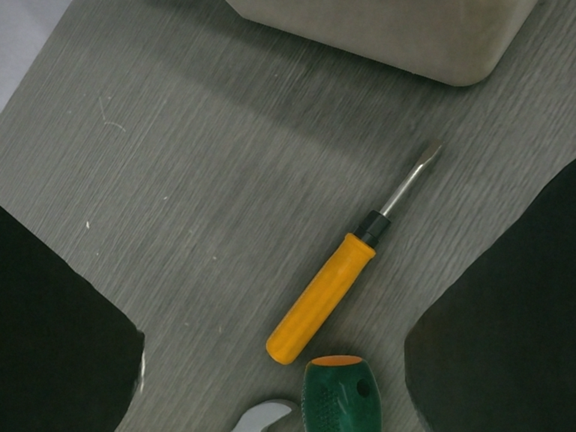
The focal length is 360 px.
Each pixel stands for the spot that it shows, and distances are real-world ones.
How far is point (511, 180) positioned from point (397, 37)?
86 millimetres

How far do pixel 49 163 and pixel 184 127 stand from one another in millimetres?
151

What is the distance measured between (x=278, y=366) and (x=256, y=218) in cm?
8.5

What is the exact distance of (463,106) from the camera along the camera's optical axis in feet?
0.62

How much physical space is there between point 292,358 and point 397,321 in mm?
55

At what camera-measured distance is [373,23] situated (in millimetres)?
171

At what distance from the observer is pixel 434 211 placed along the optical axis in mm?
181

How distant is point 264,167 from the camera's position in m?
0.23

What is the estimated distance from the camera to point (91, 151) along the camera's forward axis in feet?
1.00

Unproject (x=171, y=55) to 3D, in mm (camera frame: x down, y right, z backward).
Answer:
(-130, -95, -295)

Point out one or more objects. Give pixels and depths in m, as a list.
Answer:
- large grey wrench (260, 423): 0.180 m

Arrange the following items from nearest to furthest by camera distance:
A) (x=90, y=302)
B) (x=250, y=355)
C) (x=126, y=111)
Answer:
(x=90, y=302)
(x=250, y=355)
(x=126, y=111)

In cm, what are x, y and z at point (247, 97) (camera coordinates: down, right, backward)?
(-8.1, -2.8, -25.0)

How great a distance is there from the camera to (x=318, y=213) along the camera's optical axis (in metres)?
0.21

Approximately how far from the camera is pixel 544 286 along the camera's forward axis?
0.04 m

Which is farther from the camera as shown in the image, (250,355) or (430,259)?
(250,355)

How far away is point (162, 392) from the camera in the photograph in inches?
8.60

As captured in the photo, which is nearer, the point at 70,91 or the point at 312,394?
the point at 312,394
